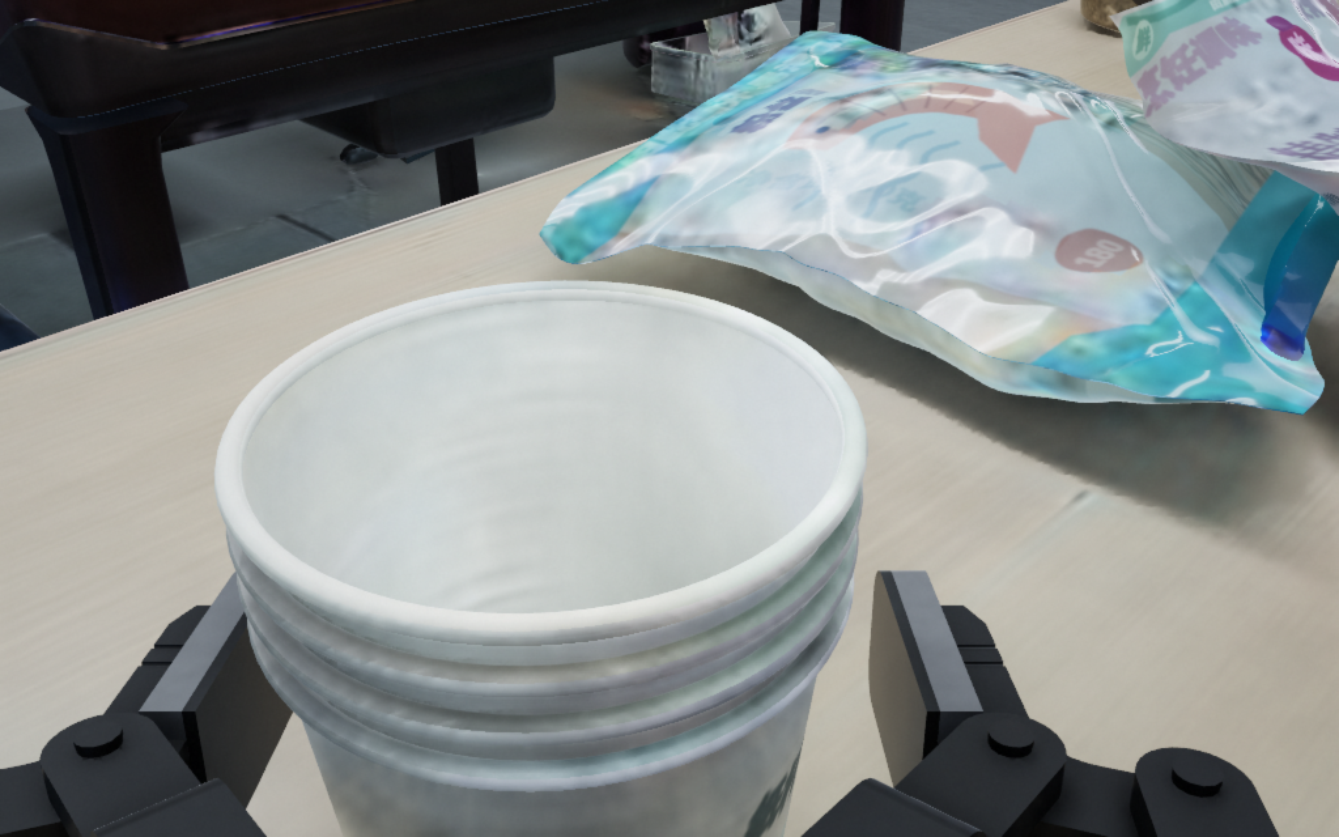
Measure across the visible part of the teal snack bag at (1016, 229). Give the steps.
True size ~ 20.3 cm
Opposite edges: (665, 128), (1312, 315)
Size in the image = sqrt((1312 - 665)**2 + (315 - 128)**2) = 673 px
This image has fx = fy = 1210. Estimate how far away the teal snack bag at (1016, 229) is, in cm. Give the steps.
Depth = focal length * true size / size in the image = 1210 * 20.3 / 673 = 36.5 cm
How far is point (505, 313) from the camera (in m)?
0.17
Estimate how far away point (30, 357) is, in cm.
36.0
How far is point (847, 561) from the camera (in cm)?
13.8
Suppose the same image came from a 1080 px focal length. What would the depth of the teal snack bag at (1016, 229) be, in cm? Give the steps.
Depth = focal length * true size / size in the image = 1080 * 20.3 / 673 = 32.6 cm
